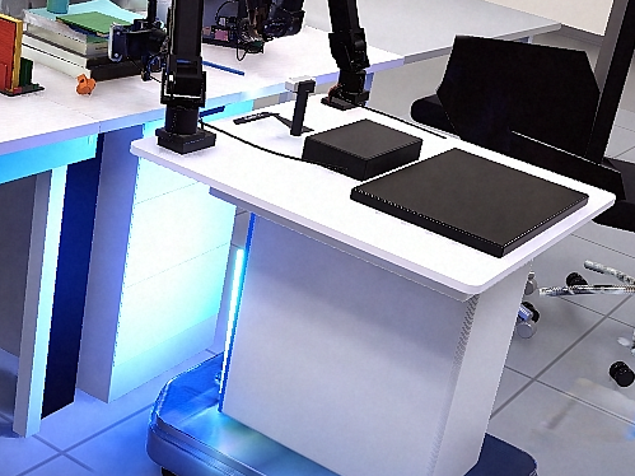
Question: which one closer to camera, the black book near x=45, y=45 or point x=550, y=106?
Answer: black book near x=45, y=45

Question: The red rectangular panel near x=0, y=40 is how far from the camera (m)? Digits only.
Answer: 2.16

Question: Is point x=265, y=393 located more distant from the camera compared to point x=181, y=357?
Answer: No.

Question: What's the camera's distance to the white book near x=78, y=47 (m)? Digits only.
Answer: 2.37

